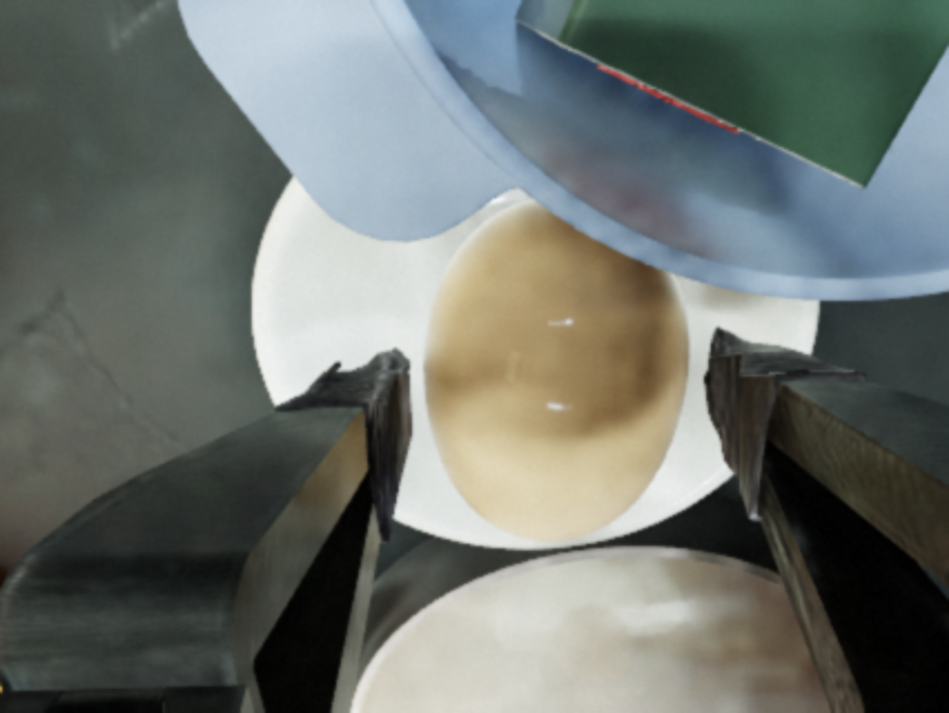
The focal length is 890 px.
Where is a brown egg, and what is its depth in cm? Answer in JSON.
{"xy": [524, 308], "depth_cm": 12.2}
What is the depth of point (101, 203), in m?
0.15
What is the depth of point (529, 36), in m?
0.12
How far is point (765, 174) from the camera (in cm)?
12.6
